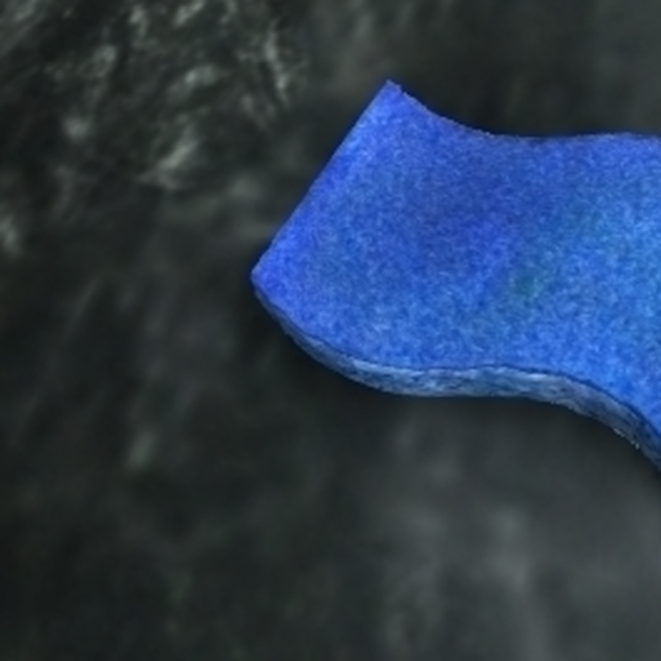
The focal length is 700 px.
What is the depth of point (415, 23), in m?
0.216
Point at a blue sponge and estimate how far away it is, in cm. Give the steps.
Pixel: (390, 285)
Opposite edges: (472, 396), (565, 137)
Apparent size = sqrt((565 - 472)**2 + (396 - 137)**2) = 275 px
True size ~ 6.6 cm
Depth = focal length * true size / apparent size = 700 * 6.6 / 275 = 16.8 cm
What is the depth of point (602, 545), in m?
0.153
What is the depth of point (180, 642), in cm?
15.7
